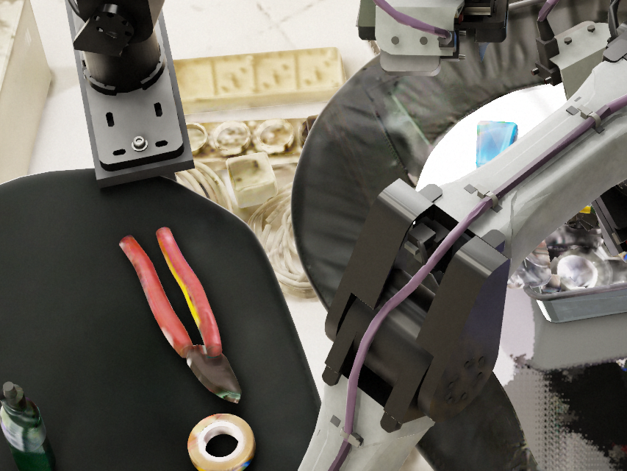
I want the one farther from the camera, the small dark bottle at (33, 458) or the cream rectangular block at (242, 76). cream rectangular block
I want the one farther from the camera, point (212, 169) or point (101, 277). point (212, 169)
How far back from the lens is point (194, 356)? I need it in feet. 6.7
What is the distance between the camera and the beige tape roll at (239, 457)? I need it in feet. 6.5
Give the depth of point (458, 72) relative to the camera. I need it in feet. 7.0
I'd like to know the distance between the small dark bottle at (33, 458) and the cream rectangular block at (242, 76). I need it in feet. 2.5
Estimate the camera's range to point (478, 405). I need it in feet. 6.4
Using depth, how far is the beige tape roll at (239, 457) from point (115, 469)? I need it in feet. 0.3
